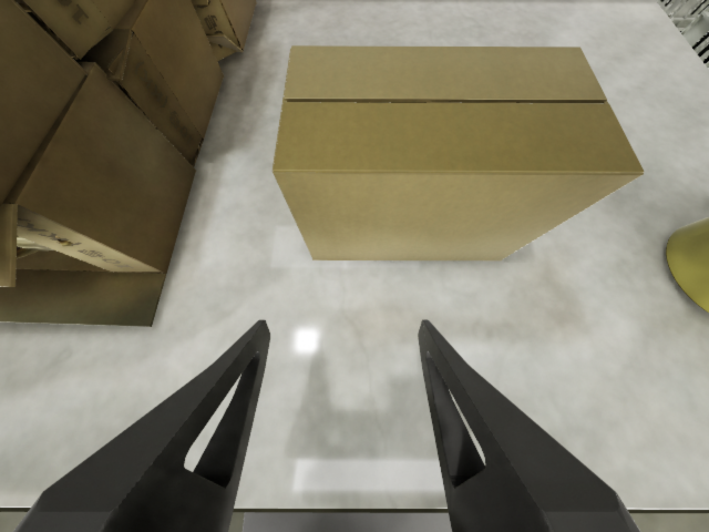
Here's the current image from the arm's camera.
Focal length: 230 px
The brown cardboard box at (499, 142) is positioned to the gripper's right.
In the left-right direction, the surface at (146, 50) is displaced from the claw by 16.6cm to the left.
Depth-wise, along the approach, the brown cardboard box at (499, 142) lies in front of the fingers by 5.4cm.
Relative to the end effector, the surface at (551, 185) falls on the right.
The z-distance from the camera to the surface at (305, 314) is 20.3cm.
